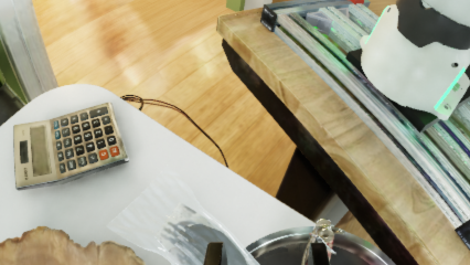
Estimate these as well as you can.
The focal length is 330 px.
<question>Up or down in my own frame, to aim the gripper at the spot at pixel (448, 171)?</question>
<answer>Move the gripper down.</answer>
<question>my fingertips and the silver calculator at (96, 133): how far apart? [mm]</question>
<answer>About 323mm from the silver calculator at (96, 133).</answer>
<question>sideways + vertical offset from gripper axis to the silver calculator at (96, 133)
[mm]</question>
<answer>Move the gripper 215mm left and 51mm down.</answer>
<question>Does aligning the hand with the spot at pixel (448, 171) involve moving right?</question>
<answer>Yep.</answer>
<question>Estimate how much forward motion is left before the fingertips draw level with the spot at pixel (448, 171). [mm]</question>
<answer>231mm from the fingertips.</answer>
